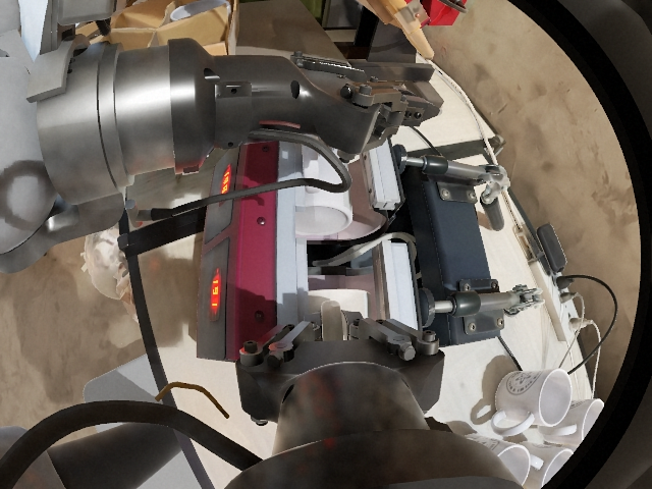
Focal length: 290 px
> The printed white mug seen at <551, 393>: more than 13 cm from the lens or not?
yes
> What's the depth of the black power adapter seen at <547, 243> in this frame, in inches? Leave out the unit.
16
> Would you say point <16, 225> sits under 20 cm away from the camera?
yes
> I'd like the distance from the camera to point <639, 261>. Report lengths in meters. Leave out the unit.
0.34
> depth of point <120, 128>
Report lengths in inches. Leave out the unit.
3
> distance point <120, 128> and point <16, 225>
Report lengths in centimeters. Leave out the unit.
7
